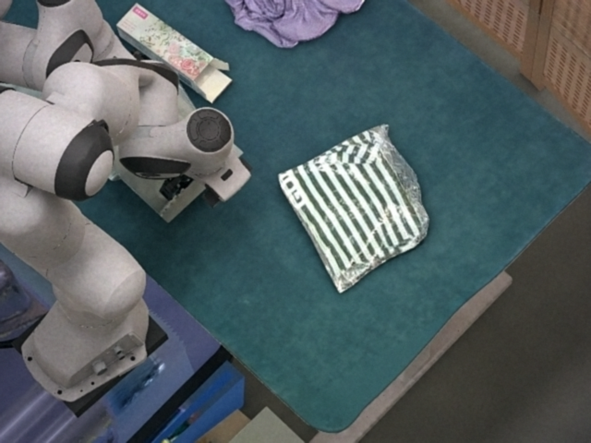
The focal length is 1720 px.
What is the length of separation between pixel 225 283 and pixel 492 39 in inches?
46.57

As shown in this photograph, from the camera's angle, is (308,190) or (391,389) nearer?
(308,190)

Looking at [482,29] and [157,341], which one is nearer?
[157,341]

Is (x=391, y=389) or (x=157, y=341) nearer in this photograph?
(x=157, y=341)

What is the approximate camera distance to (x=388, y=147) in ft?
9.79

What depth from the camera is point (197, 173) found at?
2749mm

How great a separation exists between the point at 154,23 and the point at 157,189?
13.18 inches

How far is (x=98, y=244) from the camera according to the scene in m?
2.56

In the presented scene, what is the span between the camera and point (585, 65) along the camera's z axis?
11.627 ft

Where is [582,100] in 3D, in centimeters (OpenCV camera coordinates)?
(61.3, -26.0, 367.5)

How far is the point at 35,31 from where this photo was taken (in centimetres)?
275.5

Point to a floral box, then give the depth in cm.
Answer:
[198, 61], 306.2 cm

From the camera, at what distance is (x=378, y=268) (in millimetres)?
2940

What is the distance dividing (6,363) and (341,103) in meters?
0.77

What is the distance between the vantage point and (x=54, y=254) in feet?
7.94

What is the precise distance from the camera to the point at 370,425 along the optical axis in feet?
11.68

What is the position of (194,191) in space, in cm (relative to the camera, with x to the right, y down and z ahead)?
(-17.4, -5.2, 295.6)

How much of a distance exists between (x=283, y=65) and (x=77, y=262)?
71.9 cm
